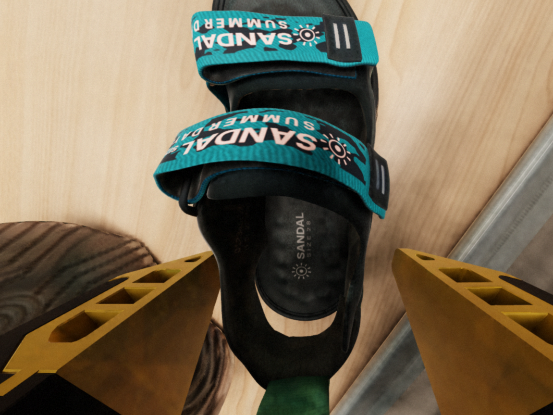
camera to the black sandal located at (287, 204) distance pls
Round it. 0.11 m
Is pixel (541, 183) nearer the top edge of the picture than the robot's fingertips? yes
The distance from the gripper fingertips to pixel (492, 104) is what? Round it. 0.15 m
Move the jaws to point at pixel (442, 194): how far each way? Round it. right: 0.10 m, then up: 0.01 m
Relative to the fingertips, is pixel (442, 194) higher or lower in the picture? higher
